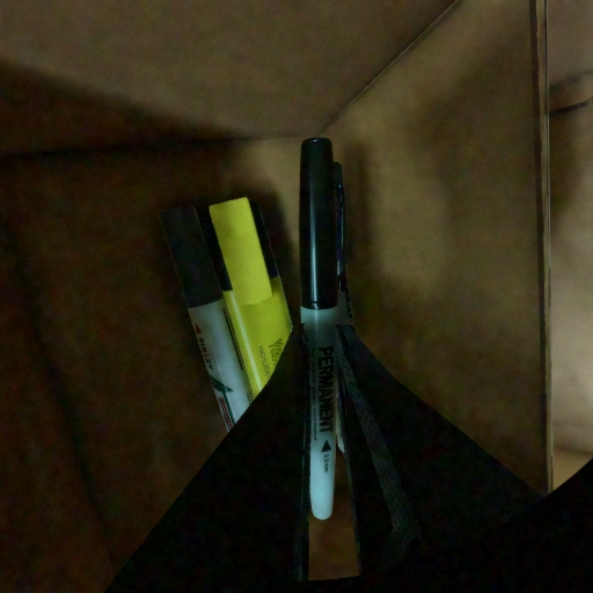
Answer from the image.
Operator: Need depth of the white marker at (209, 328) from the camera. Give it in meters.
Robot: 0.126
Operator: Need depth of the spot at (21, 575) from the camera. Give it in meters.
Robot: 0.091
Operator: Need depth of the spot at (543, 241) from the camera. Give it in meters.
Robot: 0.060
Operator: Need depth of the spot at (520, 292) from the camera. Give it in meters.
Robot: 0.068
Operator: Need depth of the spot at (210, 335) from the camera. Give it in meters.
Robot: 0.126
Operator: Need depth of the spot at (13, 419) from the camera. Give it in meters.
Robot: 0.100
